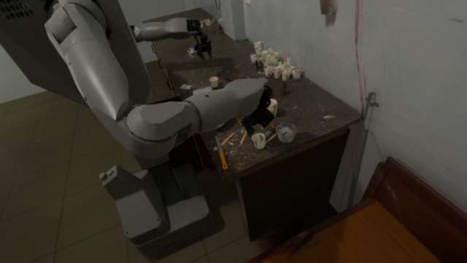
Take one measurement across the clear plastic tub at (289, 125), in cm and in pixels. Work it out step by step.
Physical span ~ 9.0 cm
Opposite edges: (276, 132), (296, 132)
Span in the image = 296 - 276 = 20 px
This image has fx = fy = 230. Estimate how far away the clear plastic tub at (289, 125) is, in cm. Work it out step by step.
Distance from the camera = focal length * physical span / span in the image = 230 * 9.0 / 20 = 103.5 cm
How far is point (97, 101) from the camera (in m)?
0.51
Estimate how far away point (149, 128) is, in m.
0.48
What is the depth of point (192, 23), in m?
1.35
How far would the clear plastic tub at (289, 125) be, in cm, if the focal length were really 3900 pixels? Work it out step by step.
Distance from the camera = focal length * physical span / span in the image = 3900 * 9.0 / 20 = 1755.0 cm
